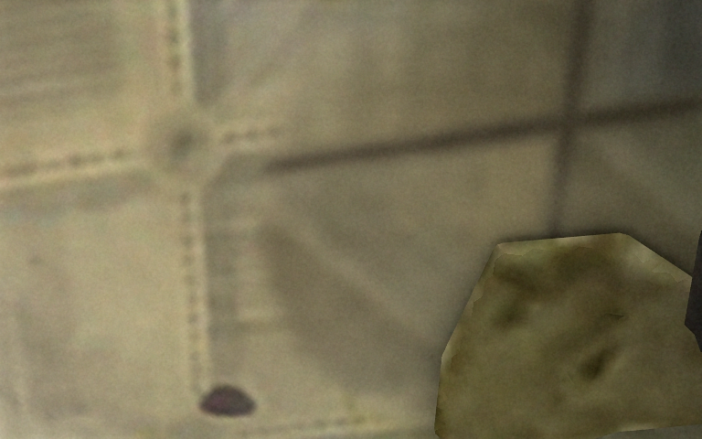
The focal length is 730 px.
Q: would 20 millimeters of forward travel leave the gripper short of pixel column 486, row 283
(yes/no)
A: Yes
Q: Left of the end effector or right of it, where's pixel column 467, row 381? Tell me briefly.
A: right
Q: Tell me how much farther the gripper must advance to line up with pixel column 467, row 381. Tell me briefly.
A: About 48 millimeters, forward only.
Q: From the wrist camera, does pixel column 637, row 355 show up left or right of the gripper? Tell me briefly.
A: Right, judging by the image.
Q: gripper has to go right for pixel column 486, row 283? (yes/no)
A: Yes
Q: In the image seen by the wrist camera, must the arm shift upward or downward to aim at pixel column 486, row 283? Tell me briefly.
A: Down, in its own frame.
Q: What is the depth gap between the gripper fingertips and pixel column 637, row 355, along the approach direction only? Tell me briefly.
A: 47 millimeters ahead.
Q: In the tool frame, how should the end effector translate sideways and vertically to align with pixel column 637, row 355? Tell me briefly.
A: You'd move 59 millimeters right and 49 millimeters down.
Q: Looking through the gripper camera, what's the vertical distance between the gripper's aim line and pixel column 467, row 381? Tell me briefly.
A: Target offset 55 millimeters down.
